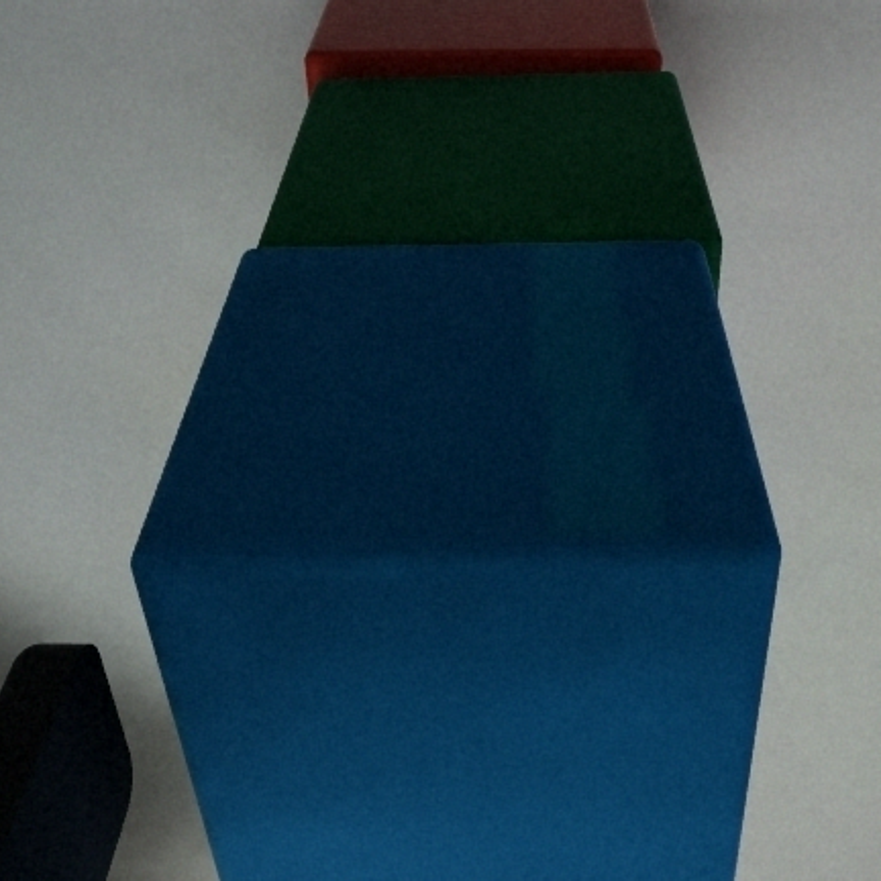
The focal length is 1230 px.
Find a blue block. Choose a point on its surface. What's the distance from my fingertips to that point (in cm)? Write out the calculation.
Where the fingertips would meet: at (561, 600), depth ≈ 12.9 cm
Blue block: at (453, 576), depth ≈ 9.1 cm
Forward = object depth − fingertip depth = 9.1 − 12.9 = -3.8 cm
Right of the fingertips ≈ -0.9 cm
Down from the fingertips ≈ -0.7 cm
Total distance = √(forward² + right² + down²) = √((-3.8)² + (-0.9)² + (-0.7)²) = 4.0 cm
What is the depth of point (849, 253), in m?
0.243
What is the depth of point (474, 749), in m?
0.103
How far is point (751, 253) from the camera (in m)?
0.243
